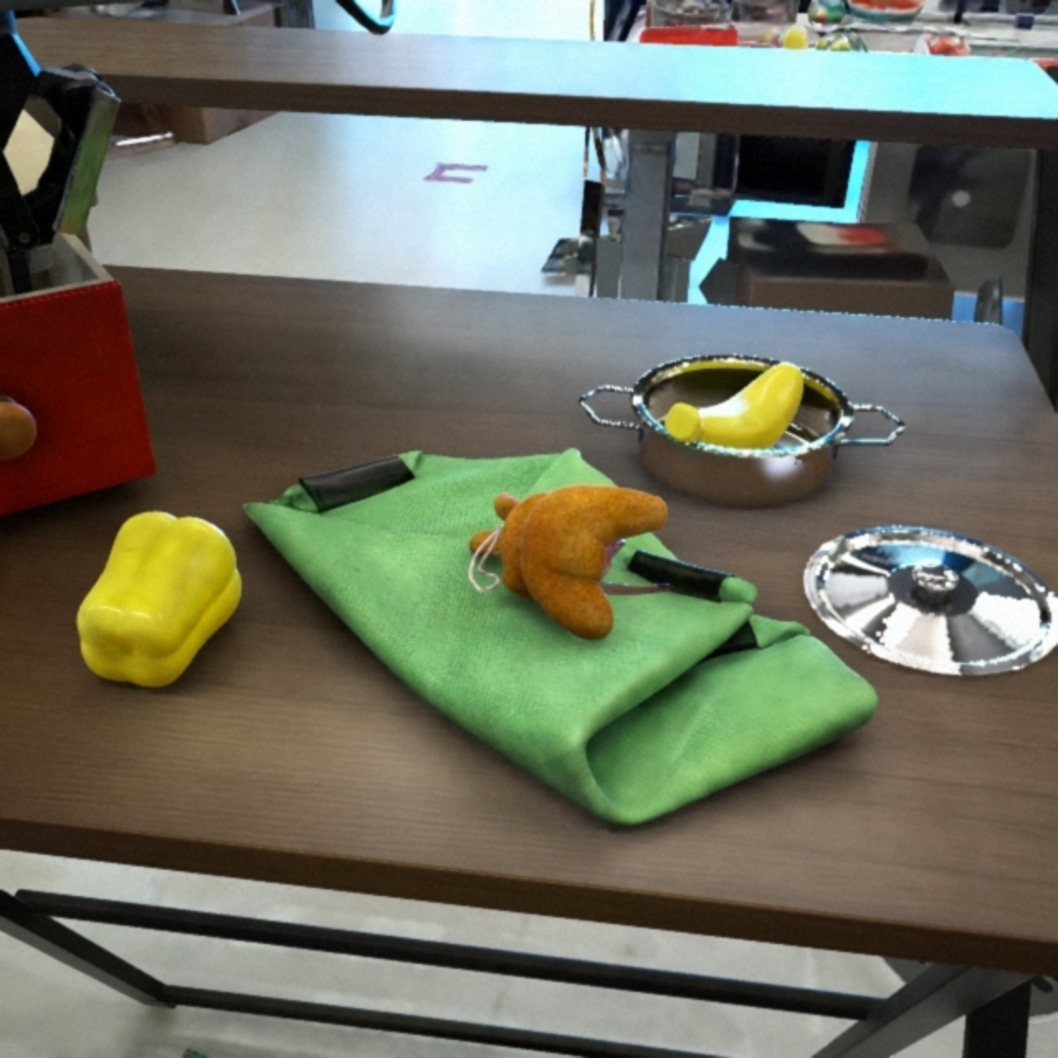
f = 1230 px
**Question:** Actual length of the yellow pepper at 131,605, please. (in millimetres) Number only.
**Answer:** 63

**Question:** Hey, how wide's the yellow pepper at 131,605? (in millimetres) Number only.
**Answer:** 45

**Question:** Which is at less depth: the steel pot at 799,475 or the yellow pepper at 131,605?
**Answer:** yellow pepper

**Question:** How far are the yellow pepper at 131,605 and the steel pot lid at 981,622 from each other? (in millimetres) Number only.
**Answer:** 310

